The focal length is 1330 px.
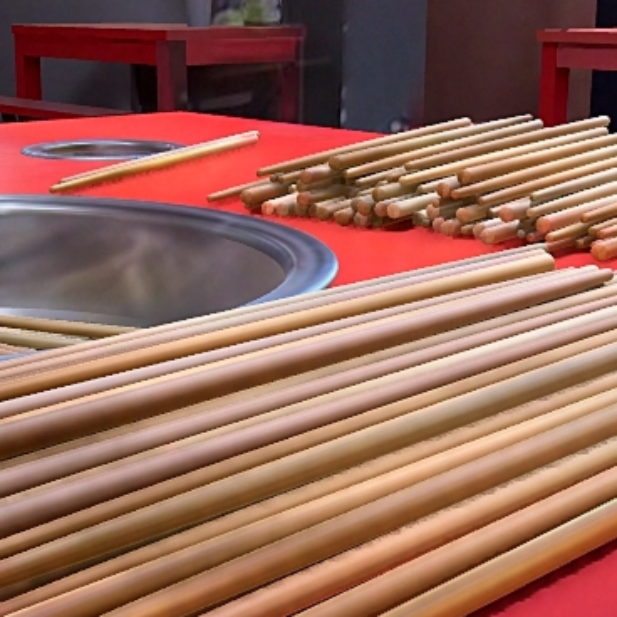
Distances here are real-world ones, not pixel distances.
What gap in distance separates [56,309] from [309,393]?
1.418 feet

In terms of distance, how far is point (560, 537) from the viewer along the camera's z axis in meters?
0.266

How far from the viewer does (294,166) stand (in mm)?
734

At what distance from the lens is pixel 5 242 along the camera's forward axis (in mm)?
728

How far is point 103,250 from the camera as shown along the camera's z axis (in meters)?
0.715

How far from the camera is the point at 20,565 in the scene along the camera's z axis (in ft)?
0.743

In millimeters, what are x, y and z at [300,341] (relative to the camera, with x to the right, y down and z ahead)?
(-2, 9, 367)

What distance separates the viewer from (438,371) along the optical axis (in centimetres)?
33.6

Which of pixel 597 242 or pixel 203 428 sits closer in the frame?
pixel 203 428

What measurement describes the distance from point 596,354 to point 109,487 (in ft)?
0.498

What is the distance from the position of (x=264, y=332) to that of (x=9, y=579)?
17.0cm

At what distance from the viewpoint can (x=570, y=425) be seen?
1.038 feet

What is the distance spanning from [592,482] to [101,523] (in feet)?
0.374

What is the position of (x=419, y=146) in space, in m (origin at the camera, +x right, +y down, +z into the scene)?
(0.064, -0.094, 0.779)

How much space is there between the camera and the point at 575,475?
30.8cm

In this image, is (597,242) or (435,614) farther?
(597,242)

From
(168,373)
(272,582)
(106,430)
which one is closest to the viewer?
(272,582)

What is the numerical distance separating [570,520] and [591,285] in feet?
0.516

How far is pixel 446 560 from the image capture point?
0.255m

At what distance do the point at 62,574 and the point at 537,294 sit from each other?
0.210m

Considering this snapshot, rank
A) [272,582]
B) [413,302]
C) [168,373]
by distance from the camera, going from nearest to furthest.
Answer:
[272,582] → [168,373] → [413,302]

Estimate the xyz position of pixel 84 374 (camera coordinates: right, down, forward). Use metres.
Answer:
(-0.058, 0.017, 0.341)

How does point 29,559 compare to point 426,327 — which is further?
point 426,327
